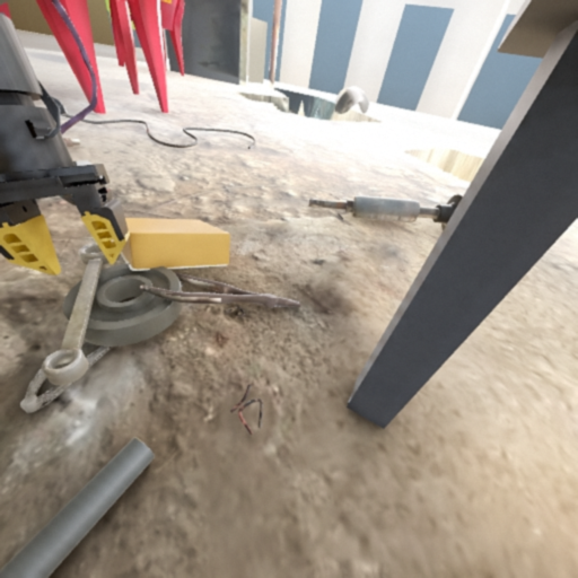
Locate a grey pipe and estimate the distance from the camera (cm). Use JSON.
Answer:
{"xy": [55, 546], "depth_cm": 16.4}

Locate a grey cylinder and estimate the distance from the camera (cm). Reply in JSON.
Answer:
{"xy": [401, 212], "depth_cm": 64.0}

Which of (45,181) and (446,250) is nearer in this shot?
(446,250)

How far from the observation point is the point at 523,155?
11.7 centimetres

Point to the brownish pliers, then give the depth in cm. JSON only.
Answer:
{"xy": [184, 278], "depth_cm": 37.8}

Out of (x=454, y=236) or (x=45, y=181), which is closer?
(x=454, y=236)

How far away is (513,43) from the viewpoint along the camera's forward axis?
153 millimetres

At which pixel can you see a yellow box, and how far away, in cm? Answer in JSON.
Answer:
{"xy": [191, 236], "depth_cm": 36.5}

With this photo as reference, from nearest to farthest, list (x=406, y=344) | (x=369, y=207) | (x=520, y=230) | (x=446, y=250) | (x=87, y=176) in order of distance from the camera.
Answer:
(x=520, y=230) → (x=446, y=250) → (x=406, y=344) → (x=87, y=176) → (x=369, y=207)

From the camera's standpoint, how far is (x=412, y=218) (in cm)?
64.7

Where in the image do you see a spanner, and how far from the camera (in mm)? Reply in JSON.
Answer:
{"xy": [69, 364], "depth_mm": 222}

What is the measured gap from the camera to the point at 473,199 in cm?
13.4

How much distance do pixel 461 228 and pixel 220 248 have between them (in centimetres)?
32.0

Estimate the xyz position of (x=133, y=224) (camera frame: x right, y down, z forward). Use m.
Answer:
(-0.221, -0.092, 0.370)

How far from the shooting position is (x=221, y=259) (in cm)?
40.1

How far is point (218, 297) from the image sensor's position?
33.1 centimetres

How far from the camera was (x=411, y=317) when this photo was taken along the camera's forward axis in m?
0.187

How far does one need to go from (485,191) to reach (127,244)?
38.6 centimetres

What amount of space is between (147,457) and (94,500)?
37mm

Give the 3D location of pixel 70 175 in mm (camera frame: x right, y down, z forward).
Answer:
(-191, -99, 228)

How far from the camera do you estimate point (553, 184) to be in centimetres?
11.7

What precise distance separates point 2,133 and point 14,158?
0.017m
